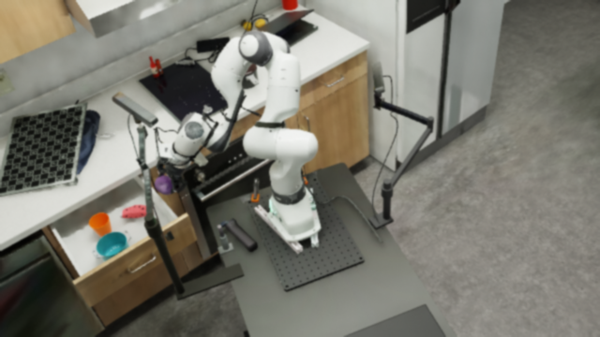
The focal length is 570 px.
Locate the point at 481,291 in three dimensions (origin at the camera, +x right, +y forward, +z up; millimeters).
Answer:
(870, 2754, -591)

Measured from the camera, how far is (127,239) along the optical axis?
7.056ft

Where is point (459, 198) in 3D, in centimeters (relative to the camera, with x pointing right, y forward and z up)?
(88.4, 317.6, -16.8)

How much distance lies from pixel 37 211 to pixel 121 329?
34.55 inches

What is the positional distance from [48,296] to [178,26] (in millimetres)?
1374

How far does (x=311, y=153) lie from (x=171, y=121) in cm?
86.7

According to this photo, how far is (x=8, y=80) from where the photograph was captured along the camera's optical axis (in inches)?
95.55

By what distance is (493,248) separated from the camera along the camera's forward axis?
2.922 meters

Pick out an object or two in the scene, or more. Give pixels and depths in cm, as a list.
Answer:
- calibration board [23, 165]: 232.0 cm
- orange cup [102, 226]: 229.5 cm
- refrigerator door [475, 50]: 312.0 cm
- dark blue cloth [91, 131]: 241.3 cm

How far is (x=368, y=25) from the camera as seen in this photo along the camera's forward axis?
2.838 m

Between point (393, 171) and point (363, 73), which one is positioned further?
point (393, 171)

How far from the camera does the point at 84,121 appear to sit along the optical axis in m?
2.417

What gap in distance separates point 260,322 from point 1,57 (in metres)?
1.291

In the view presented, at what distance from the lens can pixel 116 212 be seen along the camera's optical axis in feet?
7.757

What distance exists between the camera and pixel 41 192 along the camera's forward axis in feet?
7.408

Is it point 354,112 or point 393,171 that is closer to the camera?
point 354,112

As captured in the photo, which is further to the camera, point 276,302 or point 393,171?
point 393,171

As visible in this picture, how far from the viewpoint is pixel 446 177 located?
329.9 cm
